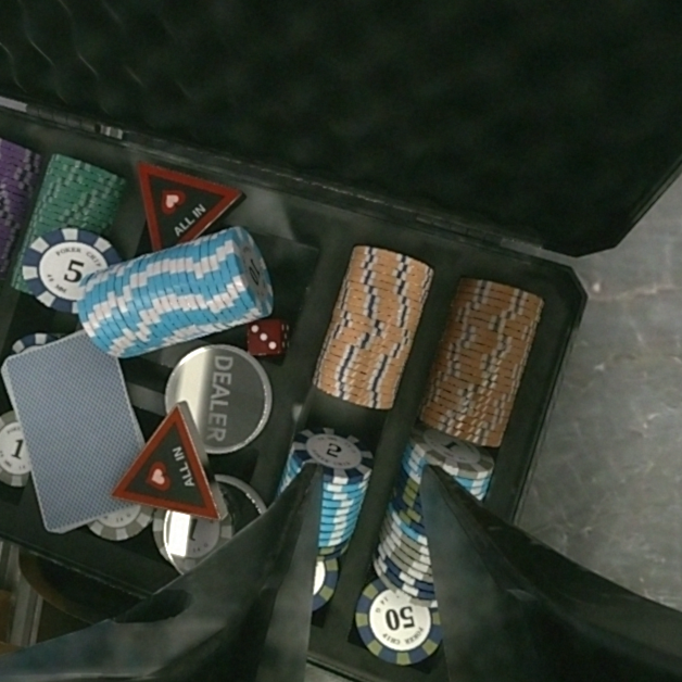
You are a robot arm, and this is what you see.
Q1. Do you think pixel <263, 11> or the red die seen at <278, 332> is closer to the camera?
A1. Pixel <263, 11>

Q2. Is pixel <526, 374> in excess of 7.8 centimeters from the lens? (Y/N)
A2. Y

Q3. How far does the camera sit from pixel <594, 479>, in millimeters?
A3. 218 millimeters

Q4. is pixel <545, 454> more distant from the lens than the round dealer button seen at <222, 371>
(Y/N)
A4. Y

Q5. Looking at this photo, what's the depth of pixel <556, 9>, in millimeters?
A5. 105 millimeters

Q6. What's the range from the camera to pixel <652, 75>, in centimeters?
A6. 11.0 centimeters

